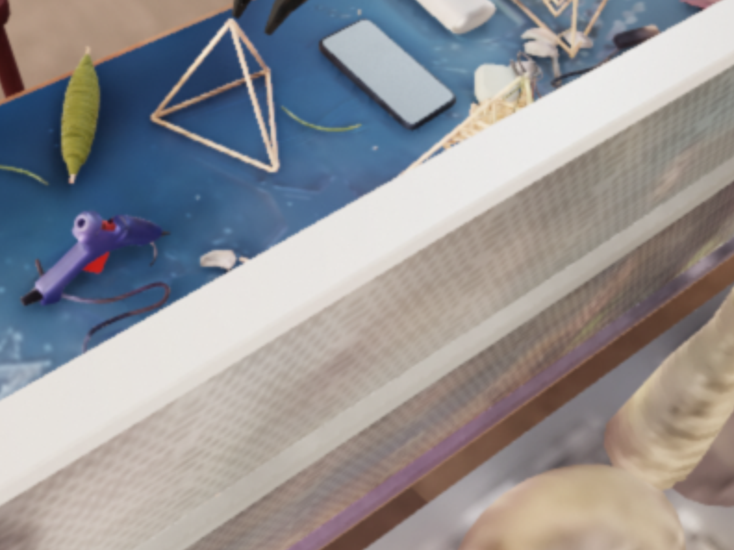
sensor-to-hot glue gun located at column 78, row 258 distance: 40.9 inches
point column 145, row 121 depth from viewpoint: 48.1 inches
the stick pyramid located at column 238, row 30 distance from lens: 45.2 inches
